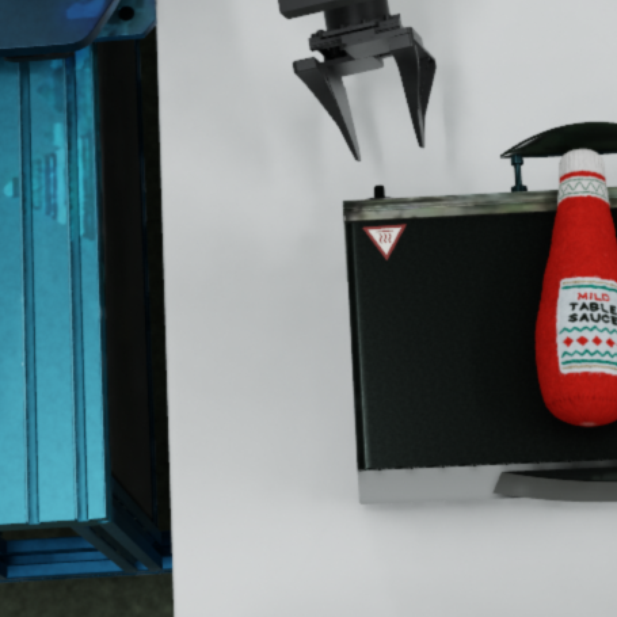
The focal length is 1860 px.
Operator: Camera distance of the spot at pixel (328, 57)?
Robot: 1.6m
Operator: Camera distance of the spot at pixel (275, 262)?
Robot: 1.7m
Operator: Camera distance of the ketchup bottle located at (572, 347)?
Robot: 1.4m
